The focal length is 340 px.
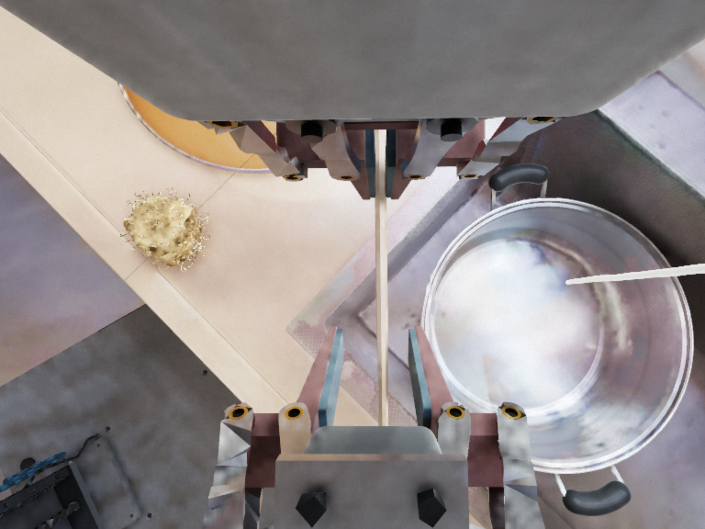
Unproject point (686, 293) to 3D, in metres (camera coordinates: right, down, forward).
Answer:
(0.438, 0.038, 0.404)

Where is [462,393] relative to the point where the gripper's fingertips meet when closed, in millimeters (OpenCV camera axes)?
(152, 148, 305)

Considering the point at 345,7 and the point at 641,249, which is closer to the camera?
the point at 345,7

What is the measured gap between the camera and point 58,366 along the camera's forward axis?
735 mm

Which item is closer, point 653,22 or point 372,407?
point 653,22

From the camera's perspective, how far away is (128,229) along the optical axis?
31.5cm

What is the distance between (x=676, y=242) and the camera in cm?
36.1

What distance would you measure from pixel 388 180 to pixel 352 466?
0.114 m

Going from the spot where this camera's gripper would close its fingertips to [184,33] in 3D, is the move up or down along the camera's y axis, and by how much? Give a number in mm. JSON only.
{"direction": "up", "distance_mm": 67}

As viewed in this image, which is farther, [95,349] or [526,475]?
[95,349]

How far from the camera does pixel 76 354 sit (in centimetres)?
73.5

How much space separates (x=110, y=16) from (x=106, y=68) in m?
0.012

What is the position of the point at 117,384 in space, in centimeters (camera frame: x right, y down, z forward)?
(-46.8, 24.4, 72.1)

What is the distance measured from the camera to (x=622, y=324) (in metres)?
0.456

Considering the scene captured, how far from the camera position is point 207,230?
0.331 m

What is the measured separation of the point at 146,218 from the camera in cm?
31.4

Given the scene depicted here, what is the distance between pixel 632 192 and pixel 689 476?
43.3 centimetres

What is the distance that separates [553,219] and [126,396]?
84.6cm

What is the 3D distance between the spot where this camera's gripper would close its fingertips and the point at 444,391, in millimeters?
58

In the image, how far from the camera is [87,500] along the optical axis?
2.131ft

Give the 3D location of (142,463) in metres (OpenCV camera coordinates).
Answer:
(-0.408, 0.394, 0.700)

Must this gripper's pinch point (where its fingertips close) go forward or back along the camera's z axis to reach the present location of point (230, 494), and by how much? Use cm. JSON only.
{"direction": "back", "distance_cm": 9.2}

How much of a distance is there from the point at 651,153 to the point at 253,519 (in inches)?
16.92

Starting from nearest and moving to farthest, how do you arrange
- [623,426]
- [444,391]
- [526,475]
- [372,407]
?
[526,475] → [444,391] → [372,407] → [623,426]

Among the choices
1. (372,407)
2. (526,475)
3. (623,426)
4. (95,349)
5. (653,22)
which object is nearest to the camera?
(653,22)

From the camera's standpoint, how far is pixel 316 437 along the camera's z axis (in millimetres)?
60

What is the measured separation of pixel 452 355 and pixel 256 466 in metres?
0.427
